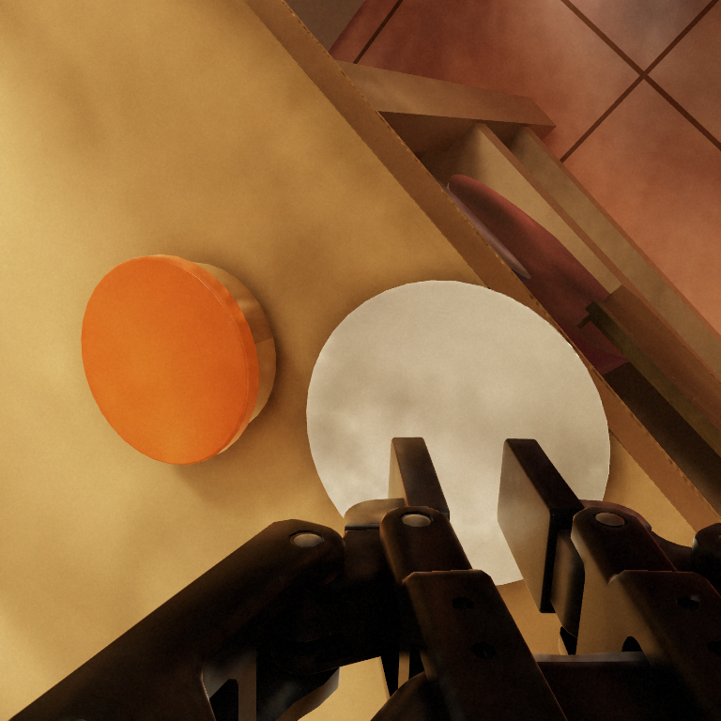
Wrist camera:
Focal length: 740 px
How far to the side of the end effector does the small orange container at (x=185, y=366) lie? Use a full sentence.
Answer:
The off-center distance of the small orange container at (x=185, y=366) from the gripper centerline is 0.080 m left.
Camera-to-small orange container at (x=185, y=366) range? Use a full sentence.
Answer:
The camera is separated from the small orange container at (x=185, y=366) by 0.266 m.
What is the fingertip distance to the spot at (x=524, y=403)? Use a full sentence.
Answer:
Measured at the fingertips, my distance to the spot at (x=524, y=403) is 0.074 m.
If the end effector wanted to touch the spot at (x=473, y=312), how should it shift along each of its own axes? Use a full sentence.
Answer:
For the jaws to reach the spot at (x=473, y=312), they need to travel 0.016 m right, 0.022 m up and 0.069 m forward.
